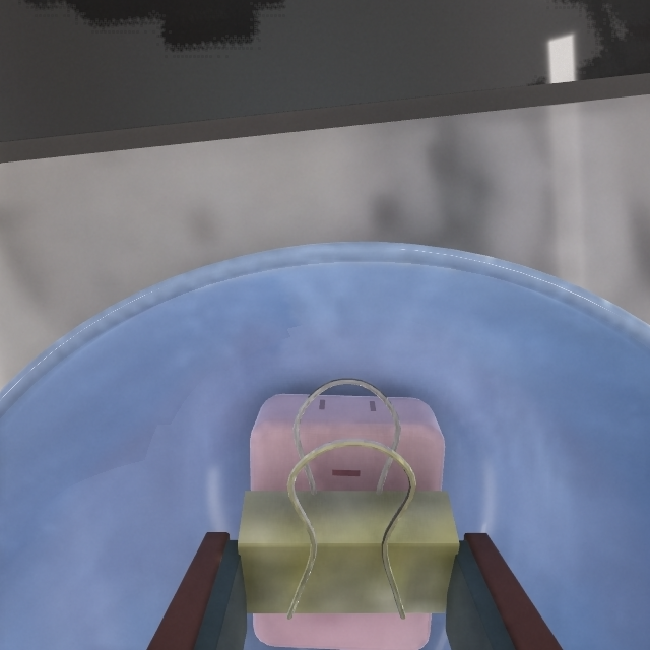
measured depth of the yellow binder clip at (360, 541)	91 millimetres
the spot at (176, 528) distance from viewpoint	147 millimetres
further back: the spot at (62, 409) or the spot at (206, 476)	the spot at (206, 476)
the spot at (387, 58) depth value	136 millimetres
the spot at (476, 89) z-depth	138 millimetres
depth at the spot at (150, 364)	115 millimetres
the yellow binder clip at (360, 541) to the spot at (62, 409) straight line	60 millimetres
depth at the spot at (81, 614)	123 millimetres
